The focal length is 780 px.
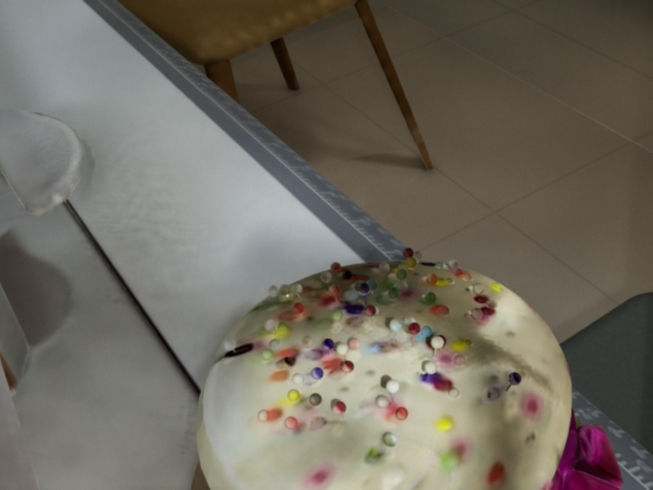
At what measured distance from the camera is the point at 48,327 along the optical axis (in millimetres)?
293

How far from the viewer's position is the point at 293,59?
79.15 inches

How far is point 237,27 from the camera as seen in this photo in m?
1.212

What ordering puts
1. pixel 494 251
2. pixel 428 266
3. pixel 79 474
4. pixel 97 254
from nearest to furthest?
1. pixel 428 266
2. pixel 79 474
3. pixel 97 254
4. pixel 494 251

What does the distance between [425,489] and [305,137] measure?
5.255 feet

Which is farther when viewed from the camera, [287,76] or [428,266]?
[287,76]

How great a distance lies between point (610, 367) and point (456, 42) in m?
1.328

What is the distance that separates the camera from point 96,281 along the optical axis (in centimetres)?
31.0

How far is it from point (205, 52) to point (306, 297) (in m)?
1.045

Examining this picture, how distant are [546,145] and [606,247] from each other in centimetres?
33.2

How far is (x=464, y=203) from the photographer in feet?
5.019

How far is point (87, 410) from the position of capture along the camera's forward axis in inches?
10.35

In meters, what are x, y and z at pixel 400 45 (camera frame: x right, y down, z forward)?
(0.193, -0.522, 2.029)

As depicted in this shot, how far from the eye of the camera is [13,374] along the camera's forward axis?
0.881ft

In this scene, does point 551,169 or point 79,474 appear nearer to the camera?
point 79,474

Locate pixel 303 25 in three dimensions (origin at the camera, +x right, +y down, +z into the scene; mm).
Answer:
(-38, -360, 1281)

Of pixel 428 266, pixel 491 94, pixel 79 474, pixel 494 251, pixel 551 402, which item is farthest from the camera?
pixel 491 94

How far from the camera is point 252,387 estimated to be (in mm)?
191

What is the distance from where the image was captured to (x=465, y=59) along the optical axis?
1952 mm

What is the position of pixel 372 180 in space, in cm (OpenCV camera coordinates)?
(9.6, -13.3, 160.7)

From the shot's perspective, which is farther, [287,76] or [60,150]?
[287,76]

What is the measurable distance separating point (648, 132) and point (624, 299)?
524mm

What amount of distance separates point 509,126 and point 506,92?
0.472 feet
